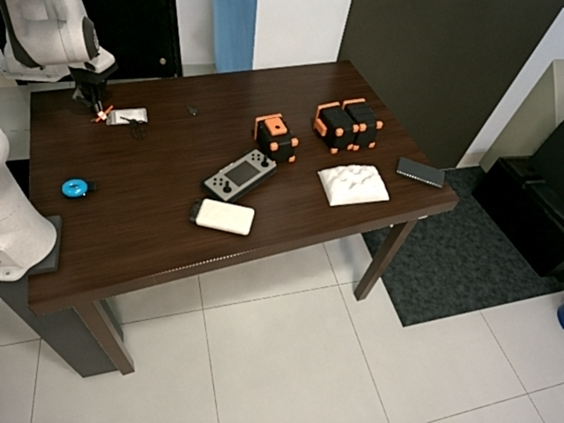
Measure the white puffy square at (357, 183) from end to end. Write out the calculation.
True span ≈ 16.3 cm
Opposite edges: (324, 187), (381, 181)
Apparent span = sqrt((381 - 324)^2 + (187 - 181)^2) = 57 px
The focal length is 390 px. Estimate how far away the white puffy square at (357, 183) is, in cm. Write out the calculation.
Depth = focal length * true span / apparent span = 390 * 16.3 / 57 = 111.5 cm
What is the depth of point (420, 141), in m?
2.047
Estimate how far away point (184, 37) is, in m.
2.331
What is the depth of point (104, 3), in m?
2.089
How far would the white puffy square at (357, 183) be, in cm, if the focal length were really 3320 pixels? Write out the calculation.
Depth = focal length * true span / apparent span = 3320 * 16.3 / 57 = 949.4 cm
